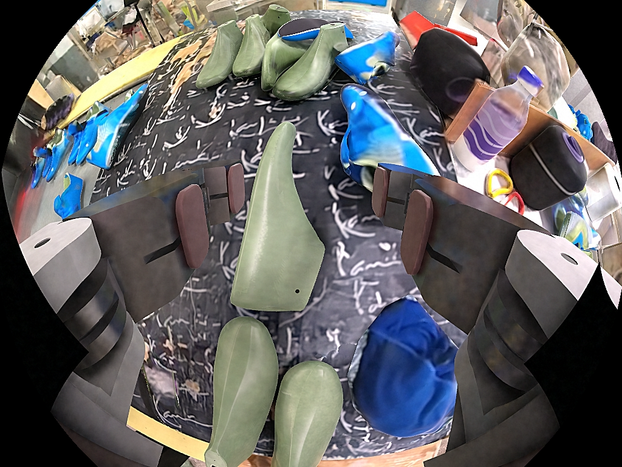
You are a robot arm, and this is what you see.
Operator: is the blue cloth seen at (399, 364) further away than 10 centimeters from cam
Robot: Yep.
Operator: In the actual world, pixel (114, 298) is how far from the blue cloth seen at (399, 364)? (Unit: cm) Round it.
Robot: 27 centimeters.
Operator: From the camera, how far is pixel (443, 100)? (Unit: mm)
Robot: 314 millimeters.
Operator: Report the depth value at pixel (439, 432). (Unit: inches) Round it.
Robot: 8 inches.
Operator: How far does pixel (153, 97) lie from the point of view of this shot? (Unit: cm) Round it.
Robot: 41 centimeters.
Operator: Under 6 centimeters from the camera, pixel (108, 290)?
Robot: Yep.
